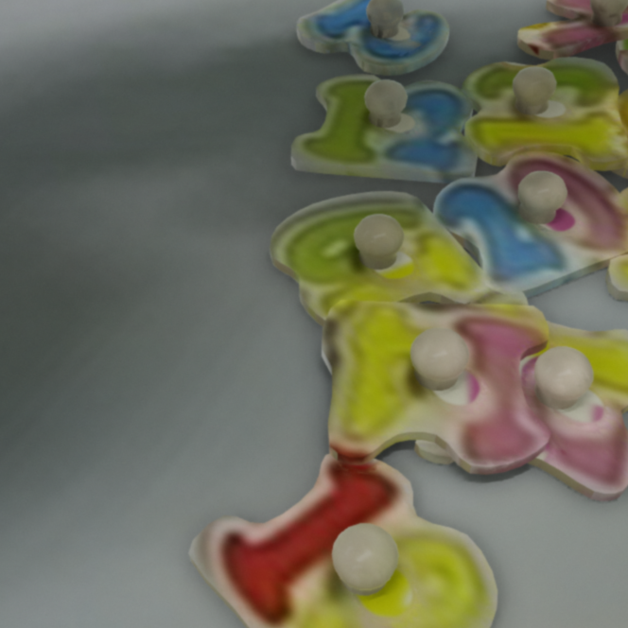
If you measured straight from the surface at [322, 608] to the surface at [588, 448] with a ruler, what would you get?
About 62 mm apart.
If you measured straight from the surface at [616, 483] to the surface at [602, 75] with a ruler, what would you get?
About 132 mm apart.
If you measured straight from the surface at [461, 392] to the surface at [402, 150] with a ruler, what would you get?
About 82 mm apart.
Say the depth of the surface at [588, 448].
I'd estimate 167 mm.
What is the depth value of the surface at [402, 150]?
About 227 mm from the camera.
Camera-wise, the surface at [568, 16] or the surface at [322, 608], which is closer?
the surface at [322, 608]
